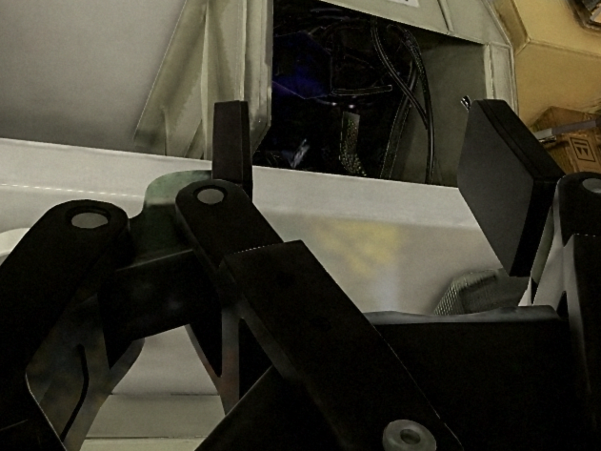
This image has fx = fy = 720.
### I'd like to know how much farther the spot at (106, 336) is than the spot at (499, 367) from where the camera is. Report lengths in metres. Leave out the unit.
0.023

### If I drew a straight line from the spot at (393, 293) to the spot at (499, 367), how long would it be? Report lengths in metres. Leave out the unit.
0.220

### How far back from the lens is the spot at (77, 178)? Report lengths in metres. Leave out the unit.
0.212

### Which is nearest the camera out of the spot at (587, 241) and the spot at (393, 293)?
spot at (587, 241)

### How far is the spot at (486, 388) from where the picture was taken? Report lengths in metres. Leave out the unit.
0.082

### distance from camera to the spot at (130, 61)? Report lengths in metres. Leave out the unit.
0.599

